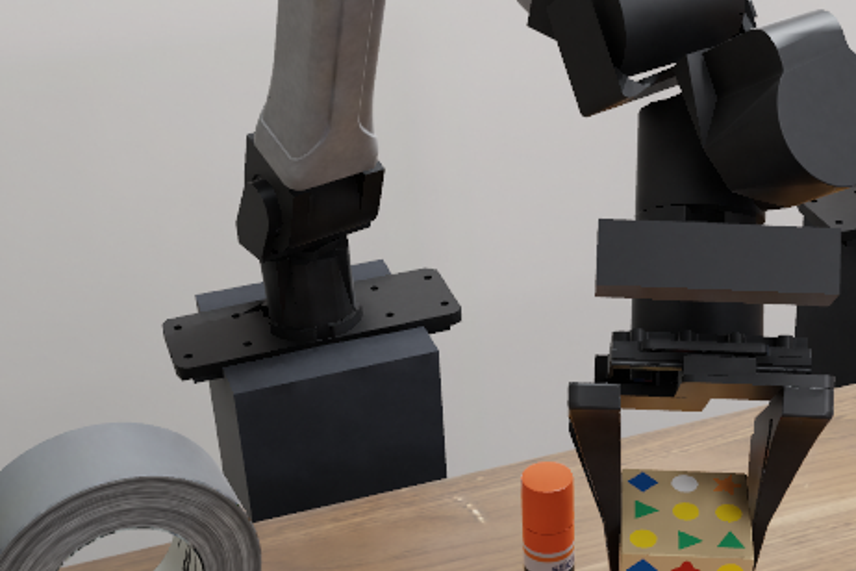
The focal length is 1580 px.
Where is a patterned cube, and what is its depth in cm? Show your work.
Location: (671, 512)
Edge pixels: (619, 557), (753, 562)
Apparent size = sqrt((753 - 619)^2 + (562 - 557)^2) = 134 px
Real size ≈ 5.7 cm
Distance = focal length * real size / apparent size = 1580 * 5.7 / 134 = 67.2 cm
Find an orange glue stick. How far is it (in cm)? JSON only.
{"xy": [541, 558], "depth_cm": 78.3}
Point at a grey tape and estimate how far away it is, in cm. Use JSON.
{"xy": [108, 481], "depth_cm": 72.0}
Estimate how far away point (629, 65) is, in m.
0.660
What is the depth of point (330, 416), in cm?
106.6
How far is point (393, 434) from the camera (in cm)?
109.4
